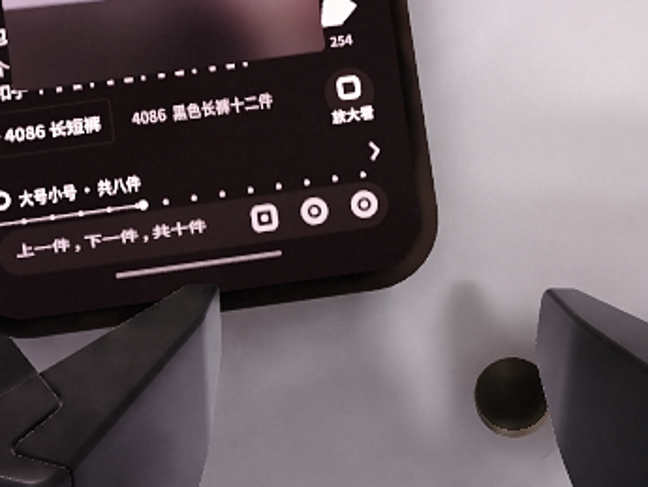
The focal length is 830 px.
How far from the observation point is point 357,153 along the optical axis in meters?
0.141

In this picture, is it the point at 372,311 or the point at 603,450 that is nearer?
the point at 603,450

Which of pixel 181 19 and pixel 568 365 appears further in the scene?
pixel 181 19

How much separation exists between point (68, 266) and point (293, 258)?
0.038m

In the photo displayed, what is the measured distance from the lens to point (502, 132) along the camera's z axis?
0.491ft

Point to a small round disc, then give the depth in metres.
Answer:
[523,408], 0.146 metres

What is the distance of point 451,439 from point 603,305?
2.23 inches

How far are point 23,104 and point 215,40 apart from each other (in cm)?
3.4

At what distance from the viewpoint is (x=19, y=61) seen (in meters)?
0.141

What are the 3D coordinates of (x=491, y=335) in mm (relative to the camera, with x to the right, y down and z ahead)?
(30, 16, 149)

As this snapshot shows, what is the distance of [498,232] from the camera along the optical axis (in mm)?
149

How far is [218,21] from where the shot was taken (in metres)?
0.142

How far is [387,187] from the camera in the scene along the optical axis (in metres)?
0.140

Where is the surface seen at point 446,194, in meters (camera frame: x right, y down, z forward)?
(0.022, -0.009, 0.149)

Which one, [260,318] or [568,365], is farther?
[260,318]

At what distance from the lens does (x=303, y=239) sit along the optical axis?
140mm

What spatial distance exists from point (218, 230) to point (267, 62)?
30mm

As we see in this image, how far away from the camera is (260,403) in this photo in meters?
0.148
